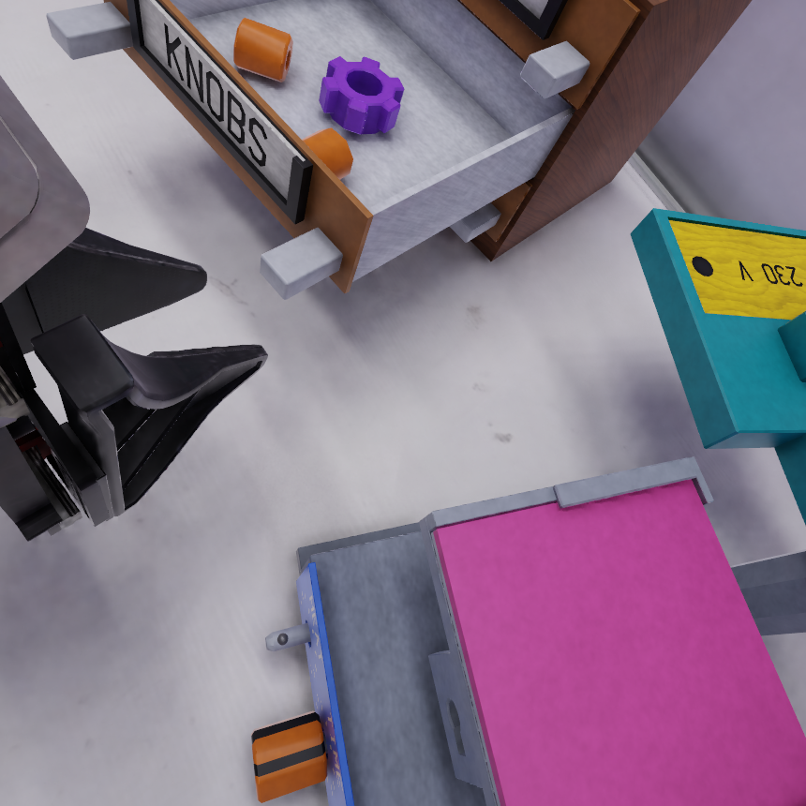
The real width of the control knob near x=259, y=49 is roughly 33 millimeters.
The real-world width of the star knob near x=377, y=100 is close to 46 millimeters.
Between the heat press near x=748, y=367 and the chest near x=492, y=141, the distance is 211 millimeters.
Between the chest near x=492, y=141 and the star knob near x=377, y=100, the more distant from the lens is the chest.
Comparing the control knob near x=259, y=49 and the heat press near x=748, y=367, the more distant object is the control knob.
